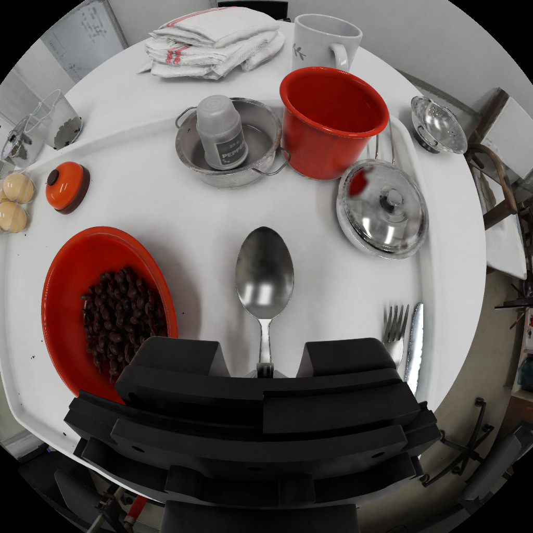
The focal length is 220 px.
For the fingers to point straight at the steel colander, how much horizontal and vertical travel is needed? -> About 24.9 cm right and 22.6 cm up.
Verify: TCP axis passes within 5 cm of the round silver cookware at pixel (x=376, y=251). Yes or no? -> No
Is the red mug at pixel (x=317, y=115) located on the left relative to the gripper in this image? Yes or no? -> No
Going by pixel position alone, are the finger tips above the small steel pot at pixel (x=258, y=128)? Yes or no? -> No.
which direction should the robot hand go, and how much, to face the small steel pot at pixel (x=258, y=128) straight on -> Approximately 0.8 cm left and 18.7 cm up.
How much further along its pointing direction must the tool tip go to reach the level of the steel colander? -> I'd say 17.2 cm.
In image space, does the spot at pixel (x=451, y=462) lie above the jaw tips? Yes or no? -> No.
